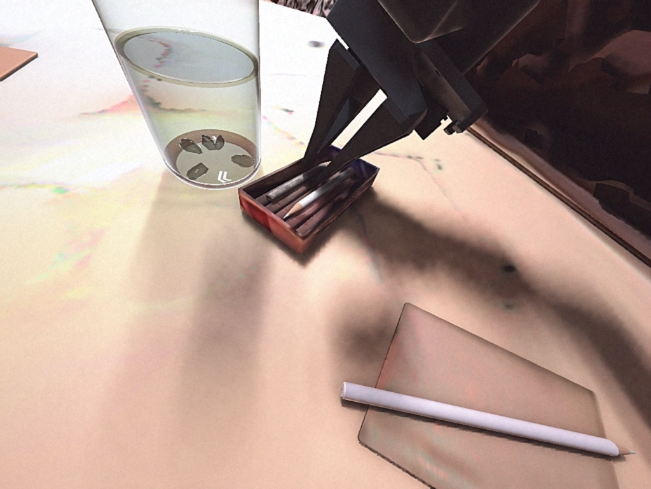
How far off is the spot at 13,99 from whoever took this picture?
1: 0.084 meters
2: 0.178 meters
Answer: 2
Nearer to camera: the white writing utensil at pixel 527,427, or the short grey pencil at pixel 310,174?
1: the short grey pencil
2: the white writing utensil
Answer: 2
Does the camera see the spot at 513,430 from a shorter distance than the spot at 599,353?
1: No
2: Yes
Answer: 2
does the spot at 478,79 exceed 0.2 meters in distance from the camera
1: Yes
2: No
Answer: 1
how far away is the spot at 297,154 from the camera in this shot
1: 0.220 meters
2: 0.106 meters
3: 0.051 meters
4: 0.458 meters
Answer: 1
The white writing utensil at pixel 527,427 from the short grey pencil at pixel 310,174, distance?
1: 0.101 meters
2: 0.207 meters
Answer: 2
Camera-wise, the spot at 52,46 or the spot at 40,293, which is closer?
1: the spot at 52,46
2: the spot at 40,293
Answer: 2
